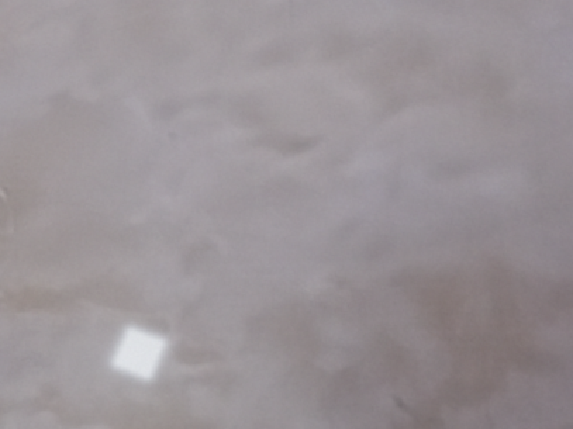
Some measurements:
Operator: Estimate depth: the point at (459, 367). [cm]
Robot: About 17 centimetres
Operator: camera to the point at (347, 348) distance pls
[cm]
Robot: About 17 centimetres
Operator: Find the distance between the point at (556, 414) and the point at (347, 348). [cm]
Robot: About 6 centimetres
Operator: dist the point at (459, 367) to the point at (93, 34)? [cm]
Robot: About 16 centimetres
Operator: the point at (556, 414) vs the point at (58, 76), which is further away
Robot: The point at (58, 76)
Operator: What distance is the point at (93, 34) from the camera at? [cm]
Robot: About 21 centimetres
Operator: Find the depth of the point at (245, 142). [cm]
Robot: About 19 centimetres
